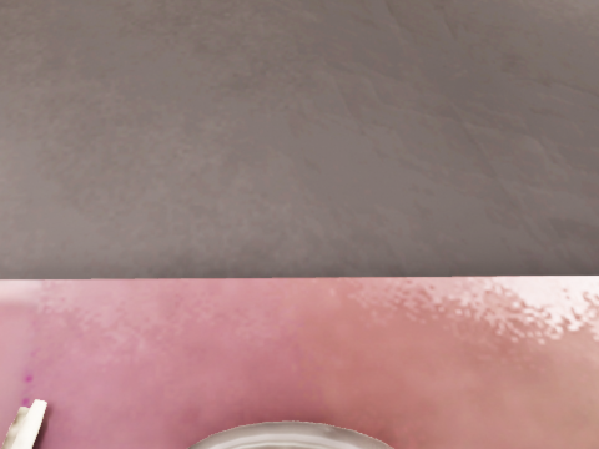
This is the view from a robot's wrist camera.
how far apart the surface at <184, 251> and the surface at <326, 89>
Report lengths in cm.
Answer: Approximately 6.2 cm.
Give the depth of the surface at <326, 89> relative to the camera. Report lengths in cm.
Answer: Approximately 17.8 cm.
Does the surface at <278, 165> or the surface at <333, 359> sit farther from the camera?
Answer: The surface at <278, 165>.
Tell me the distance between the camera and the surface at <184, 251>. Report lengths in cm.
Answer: Approximately 14.5 cm.
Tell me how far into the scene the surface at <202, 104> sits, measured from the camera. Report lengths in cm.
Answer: Approximately 17.3 cm.
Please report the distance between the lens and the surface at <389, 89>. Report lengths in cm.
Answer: Approximately 17.9 cm.
